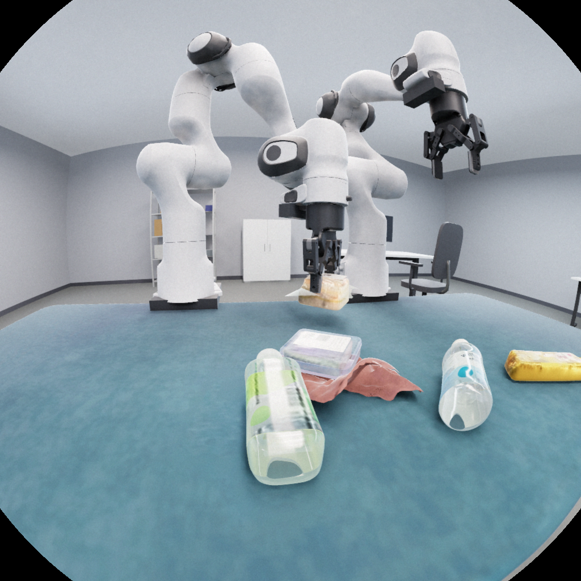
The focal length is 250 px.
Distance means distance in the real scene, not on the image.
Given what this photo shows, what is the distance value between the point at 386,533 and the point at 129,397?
11.05 inches

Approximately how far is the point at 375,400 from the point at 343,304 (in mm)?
236

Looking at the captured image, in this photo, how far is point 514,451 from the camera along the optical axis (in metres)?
0.13

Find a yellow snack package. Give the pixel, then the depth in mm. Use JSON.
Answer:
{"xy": [519, 361], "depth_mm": 234}

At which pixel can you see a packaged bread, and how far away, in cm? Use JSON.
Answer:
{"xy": [335, 291], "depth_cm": 44.6}

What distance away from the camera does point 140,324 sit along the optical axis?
45.5cm

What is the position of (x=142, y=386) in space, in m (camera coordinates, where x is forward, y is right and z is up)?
(0.254, -0.181, -0.117)

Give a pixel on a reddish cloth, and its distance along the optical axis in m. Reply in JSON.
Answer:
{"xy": [370, 376], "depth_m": 0.285}

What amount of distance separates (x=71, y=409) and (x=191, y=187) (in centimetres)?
54.6

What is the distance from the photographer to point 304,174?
43.4 cm

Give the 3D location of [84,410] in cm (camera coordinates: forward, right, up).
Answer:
(18.5, -22.6, -13.1)

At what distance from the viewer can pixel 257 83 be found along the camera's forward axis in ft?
1.34

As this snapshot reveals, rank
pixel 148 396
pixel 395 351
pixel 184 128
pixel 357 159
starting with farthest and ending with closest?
pixel 357 159 > pixel 184 128 > pixel 395 351 > pixel 148 396

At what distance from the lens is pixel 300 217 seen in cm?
48.9

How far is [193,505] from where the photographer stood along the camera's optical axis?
118 millimetres

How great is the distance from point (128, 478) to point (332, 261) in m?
0.48

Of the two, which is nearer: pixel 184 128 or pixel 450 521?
pixel 450 521

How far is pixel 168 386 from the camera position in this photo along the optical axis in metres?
0.26

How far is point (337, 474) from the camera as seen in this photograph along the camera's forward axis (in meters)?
0.15

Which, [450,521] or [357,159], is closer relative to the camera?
[450,521]
